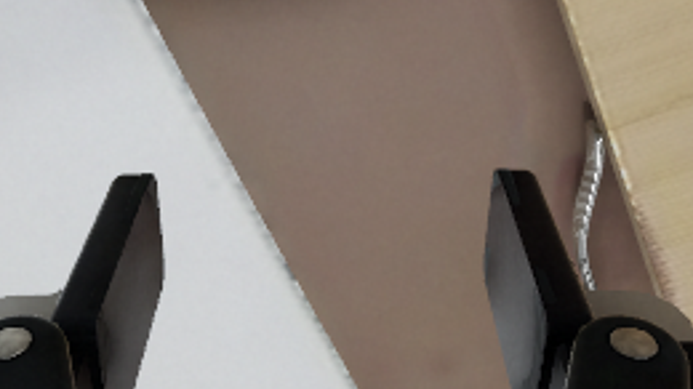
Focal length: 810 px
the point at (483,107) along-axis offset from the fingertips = 9.6 centimetres.
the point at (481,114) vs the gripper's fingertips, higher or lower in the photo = Higher.
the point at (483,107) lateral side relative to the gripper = Right.
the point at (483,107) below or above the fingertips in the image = Above.
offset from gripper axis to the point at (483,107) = 4.6 centimetres to the right / 2.7 centimetres down.
